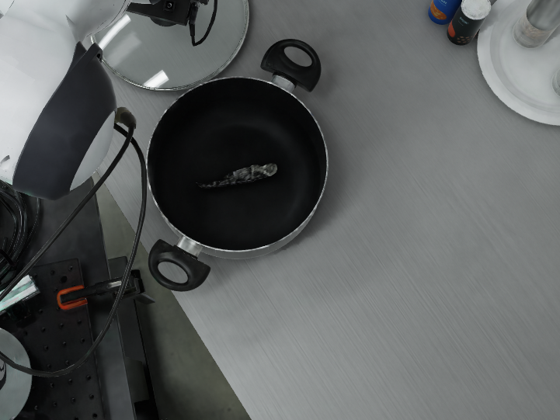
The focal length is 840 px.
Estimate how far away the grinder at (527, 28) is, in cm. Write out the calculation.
True size ≈ 4.9 cm
Edges: (517, 21), (545, 41)
Size in the image = √((545 - 517)² + (41 - 21)²) = 34 px
Distance from the camera = focal length · true size / size in the image = 840 · 4.9 / 34 = 121.1 cm
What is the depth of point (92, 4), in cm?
63.5
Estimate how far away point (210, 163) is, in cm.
123.0
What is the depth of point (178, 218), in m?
1.21
